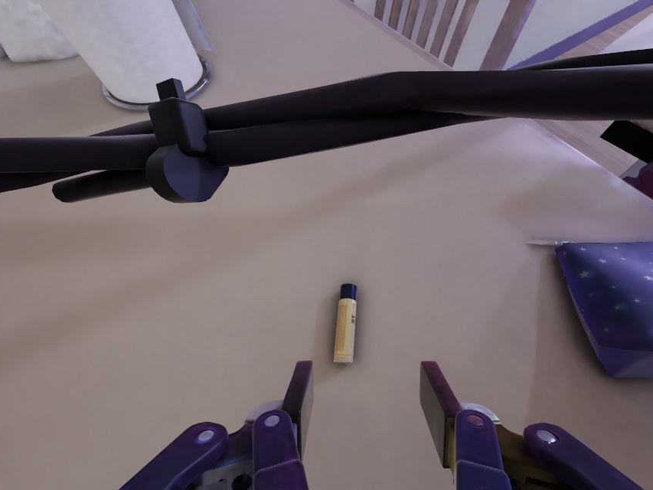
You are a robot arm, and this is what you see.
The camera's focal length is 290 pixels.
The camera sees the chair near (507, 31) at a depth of 487 mm.
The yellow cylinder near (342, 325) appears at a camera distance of 248 mm.
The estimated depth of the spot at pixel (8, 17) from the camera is 463 mm.
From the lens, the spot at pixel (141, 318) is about 282 mm away.
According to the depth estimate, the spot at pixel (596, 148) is 1369 mm from the camera.
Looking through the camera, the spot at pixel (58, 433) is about 241 mm away.
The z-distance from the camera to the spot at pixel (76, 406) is 249 mm.
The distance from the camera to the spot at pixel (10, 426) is 246 mm.
